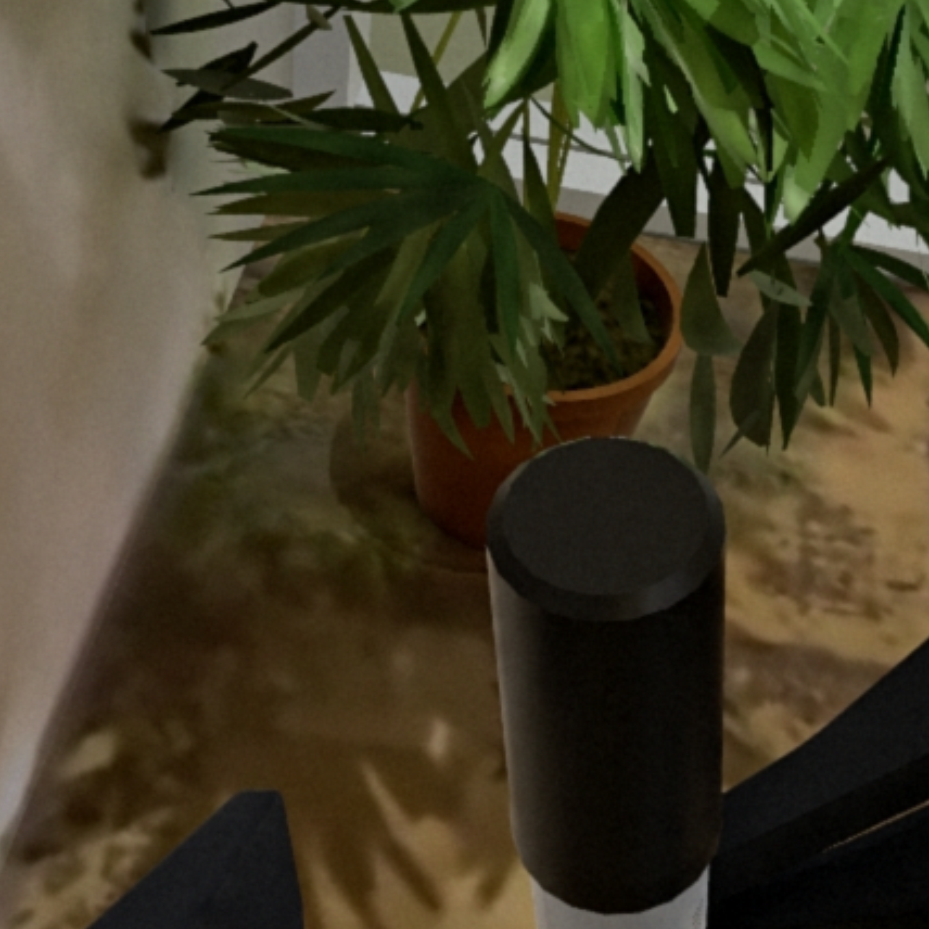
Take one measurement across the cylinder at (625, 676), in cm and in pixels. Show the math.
True size: about 1.6 cm
Edges: (499, 676), (724, 676)
Size in the image = 724 - 499 = 225 px
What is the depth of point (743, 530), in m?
1.255
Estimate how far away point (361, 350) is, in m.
0.732
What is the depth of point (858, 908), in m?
0.183
